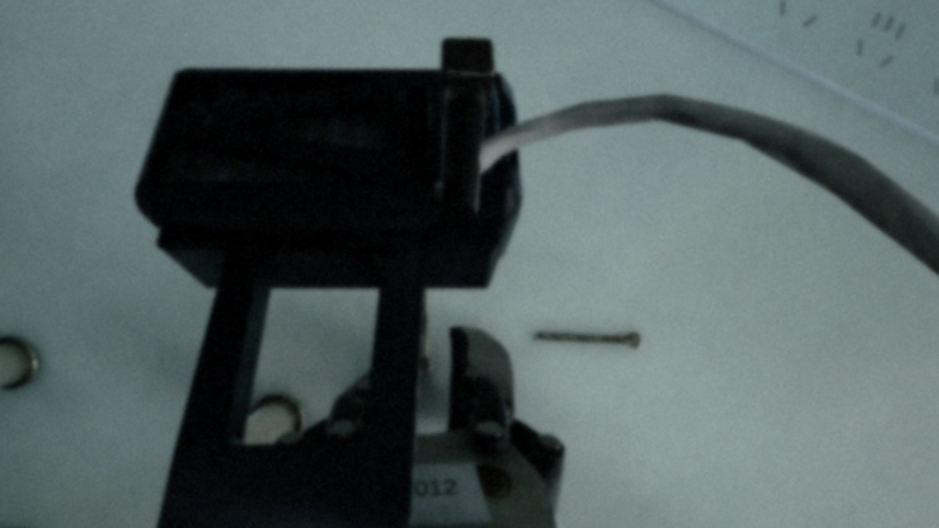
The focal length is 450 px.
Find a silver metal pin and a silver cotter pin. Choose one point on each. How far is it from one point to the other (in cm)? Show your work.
Silver metal pin: at (12, 353), depth ≈ 21.4 cm
Silver cotter pin: at (637, 335), depth ≈ 22.1 cm
Difference in the image plane ≈ 30.0 cm
Depth difference = 22.1 - 21.4 = 0.7 cm
Distance = √(difference in the image plane² + depth difference²) = √(30.0² + 0.7²) = 30.0 cm
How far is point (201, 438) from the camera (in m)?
0.062
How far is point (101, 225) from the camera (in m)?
0.220
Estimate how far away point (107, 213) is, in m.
0.220
